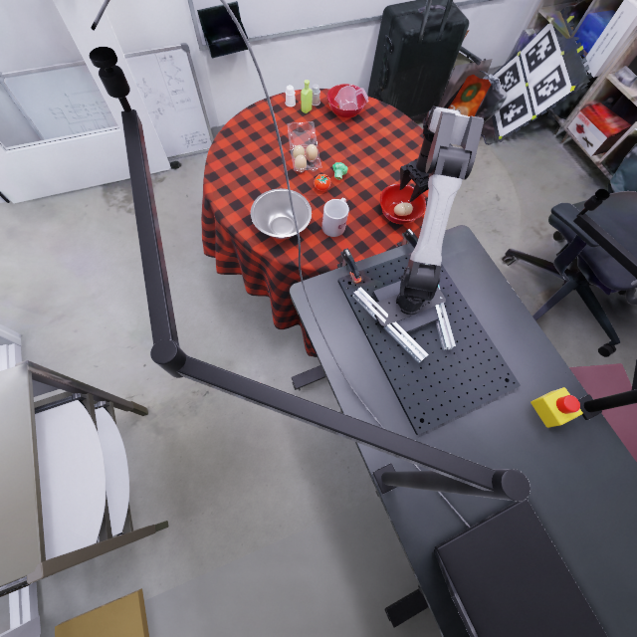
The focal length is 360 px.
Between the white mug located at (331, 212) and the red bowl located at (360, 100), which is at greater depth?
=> The red bowl, I'd say.
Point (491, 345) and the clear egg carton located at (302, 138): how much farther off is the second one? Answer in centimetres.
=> 44 centimeters behind.
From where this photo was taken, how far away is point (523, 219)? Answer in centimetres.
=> About 226 centimeters.
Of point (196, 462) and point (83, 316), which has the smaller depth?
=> The closer one is point (196, 462).
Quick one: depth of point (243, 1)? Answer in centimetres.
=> 178 centimeters.
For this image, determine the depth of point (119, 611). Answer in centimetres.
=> That's 134 centimeters.
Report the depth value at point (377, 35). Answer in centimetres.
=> Estimated at 219 centimeters.
